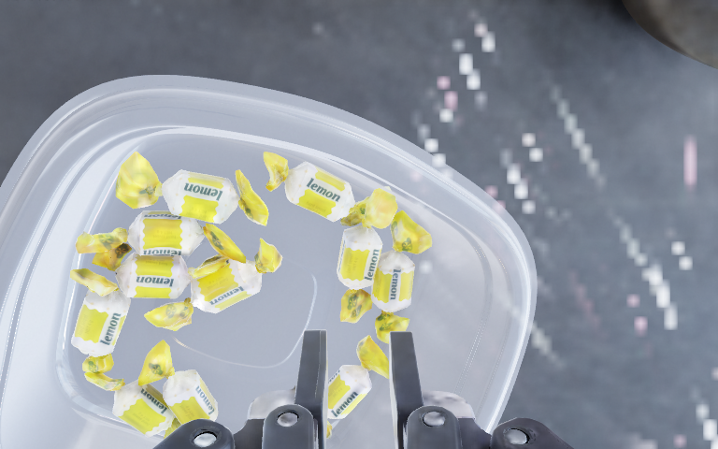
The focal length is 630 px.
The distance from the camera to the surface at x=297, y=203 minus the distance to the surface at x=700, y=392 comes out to -9cm.
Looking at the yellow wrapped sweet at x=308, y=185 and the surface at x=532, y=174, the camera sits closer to the yellow wrapped sweet at x=308, y=185.
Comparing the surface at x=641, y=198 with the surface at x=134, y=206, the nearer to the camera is the surface at x=134, y=206.
